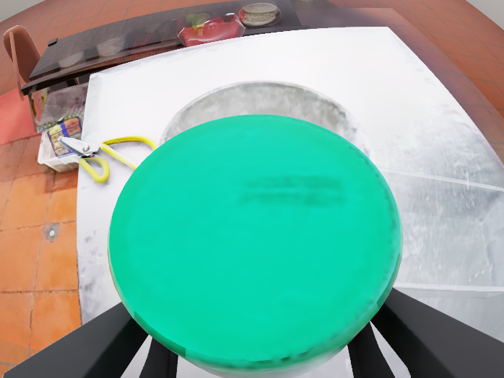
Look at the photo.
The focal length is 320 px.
The arm's lateral step to align the jaws with the yellow handled scissors at [84, 148] is 9.4 in to the left.
The remaining forward travel before the fingers are even with the yellow handled scissors at [84, 148] is 11.9 in.
